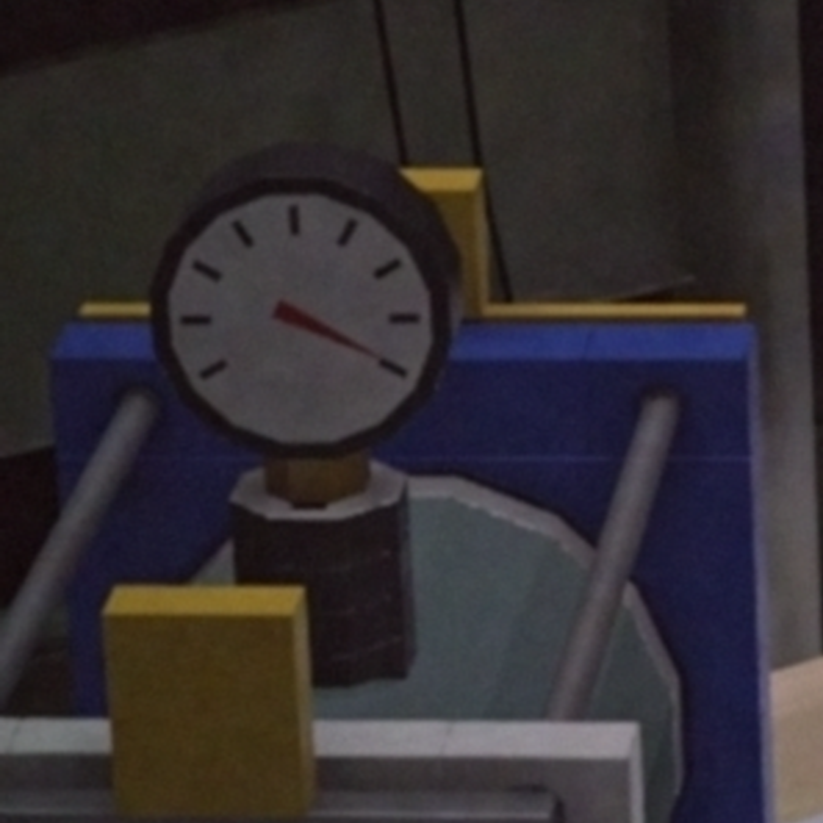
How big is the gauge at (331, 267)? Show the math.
Real size ≈ 4.7 cm
Opposite edges: (215, 431), (399, 172)
Size in the image = √((399 - 215)² + (431 - 172)²) = 318 px
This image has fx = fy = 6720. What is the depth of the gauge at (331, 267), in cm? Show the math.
Depth = focal length · real size / size in the image = 6720 · 4.7 / 318 = 99.3 cm
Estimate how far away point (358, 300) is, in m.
0.975
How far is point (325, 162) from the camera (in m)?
0.975
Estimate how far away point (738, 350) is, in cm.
106.4
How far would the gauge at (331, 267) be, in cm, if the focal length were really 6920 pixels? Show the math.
Depth = focal length · real size / size in the image = 6920 · 4.7 / 318 = 102.3 cm
